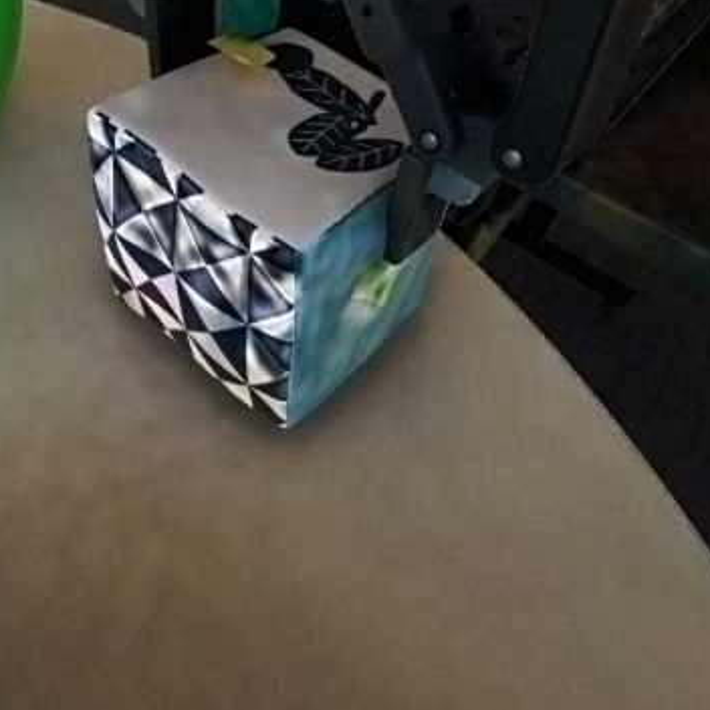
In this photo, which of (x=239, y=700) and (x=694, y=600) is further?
(x=694, y=600)

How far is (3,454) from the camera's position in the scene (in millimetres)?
191

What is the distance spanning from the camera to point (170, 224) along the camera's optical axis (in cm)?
16.8

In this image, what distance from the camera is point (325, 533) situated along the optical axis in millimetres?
197

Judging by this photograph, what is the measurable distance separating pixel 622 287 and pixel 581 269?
0.100 meters

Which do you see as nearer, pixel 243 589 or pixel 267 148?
pixel 267 148

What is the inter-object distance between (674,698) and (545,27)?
17.2 centimetres

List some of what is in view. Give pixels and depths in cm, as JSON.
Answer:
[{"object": "printed cube", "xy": [289, 234], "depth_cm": 14.6}]

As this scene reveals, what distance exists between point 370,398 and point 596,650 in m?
0.093

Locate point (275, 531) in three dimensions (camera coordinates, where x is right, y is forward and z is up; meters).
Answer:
(-0.024, 0.194, -0.049)

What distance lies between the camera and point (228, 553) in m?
0.188

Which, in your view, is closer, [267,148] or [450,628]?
[267,148]

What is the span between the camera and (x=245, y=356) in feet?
0.584

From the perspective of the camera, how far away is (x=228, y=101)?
6.82 inches

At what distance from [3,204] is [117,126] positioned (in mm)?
114

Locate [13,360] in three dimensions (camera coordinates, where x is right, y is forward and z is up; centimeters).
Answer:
(-11.3, 20.9, -0.1)

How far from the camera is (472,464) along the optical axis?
0.713ft

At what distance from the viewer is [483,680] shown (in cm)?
18.4
